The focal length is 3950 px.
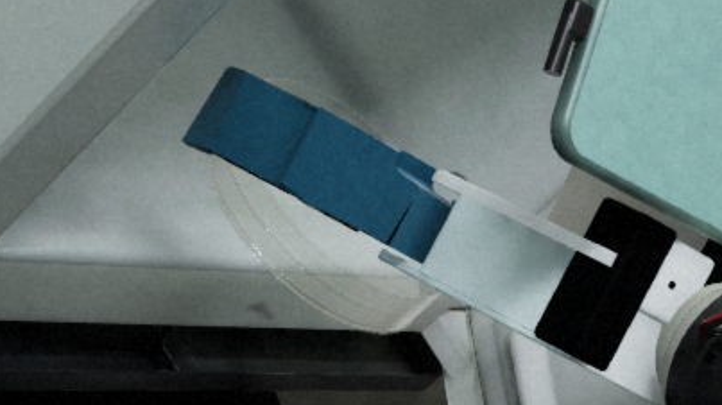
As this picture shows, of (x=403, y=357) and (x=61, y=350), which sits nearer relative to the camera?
(x=61, y=350)

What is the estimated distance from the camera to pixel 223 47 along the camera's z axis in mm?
1426

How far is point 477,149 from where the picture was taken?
1.44 m

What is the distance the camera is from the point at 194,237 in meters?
1.32

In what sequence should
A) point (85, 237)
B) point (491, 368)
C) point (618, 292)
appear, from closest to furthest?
1. point (618, 292)
2. point (85, 237)
3. point (491, 368)

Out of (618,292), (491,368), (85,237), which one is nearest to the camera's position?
(618,292)

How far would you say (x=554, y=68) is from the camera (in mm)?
1068

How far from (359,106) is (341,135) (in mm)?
279

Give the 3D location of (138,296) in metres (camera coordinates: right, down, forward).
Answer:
(-0.073, 0.031, 1.308)

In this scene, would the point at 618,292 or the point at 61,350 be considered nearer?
the point at 618,292

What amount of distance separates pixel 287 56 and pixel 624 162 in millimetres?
389

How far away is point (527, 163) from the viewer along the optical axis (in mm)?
1428

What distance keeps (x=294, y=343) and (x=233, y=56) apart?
0.348ft

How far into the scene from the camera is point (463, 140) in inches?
56.87

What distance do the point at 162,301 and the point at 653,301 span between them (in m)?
0.26

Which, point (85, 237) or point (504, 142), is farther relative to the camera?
point (504, 142)

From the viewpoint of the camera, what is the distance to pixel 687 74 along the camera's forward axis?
1098 millimetres

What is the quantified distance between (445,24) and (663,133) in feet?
1.20

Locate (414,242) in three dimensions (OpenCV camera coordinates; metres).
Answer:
(0.016, 0.012, 1.170)

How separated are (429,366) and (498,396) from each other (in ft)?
0.25

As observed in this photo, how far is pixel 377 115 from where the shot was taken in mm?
1465

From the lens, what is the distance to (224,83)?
1235 millimetres

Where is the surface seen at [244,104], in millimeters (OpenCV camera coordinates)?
(-36, -30, 1216)
